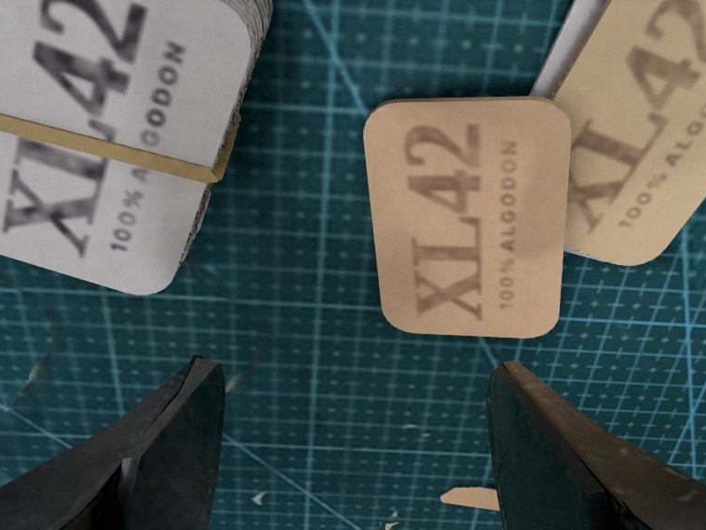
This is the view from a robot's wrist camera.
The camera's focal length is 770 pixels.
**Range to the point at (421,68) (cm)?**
14.8 cm

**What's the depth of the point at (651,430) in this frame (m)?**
0.207 m

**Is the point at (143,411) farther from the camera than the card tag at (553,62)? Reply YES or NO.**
NO

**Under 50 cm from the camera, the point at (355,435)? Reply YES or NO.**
YES

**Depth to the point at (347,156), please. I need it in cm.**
15.9 cm

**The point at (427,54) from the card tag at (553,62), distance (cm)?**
2.4 cm

